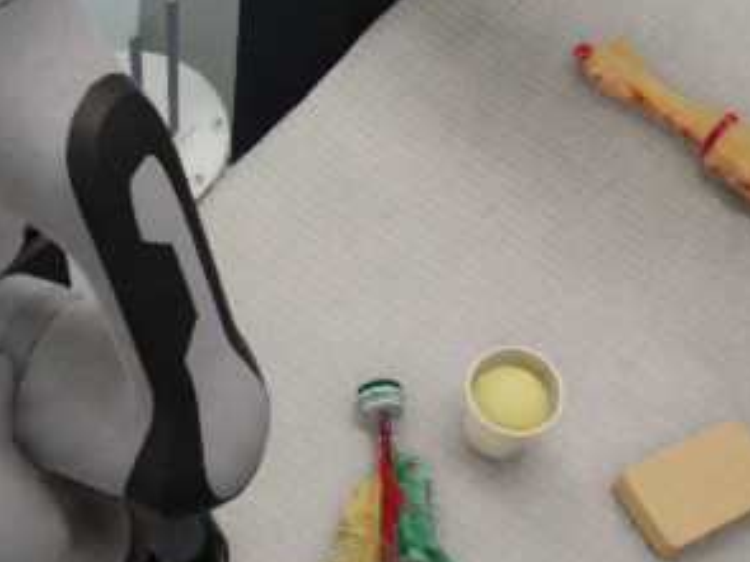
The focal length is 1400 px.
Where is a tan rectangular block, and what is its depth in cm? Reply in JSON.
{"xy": [687, 471], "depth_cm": 106.0}
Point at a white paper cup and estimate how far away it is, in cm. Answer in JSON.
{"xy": [522, 359], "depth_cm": 105.6}
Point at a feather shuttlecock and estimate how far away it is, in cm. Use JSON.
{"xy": [380, 403], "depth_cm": 106.8}
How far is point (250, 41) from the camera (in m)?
1.484
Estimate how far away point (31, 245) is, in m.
1.154
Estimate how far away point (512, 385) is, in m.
1.035
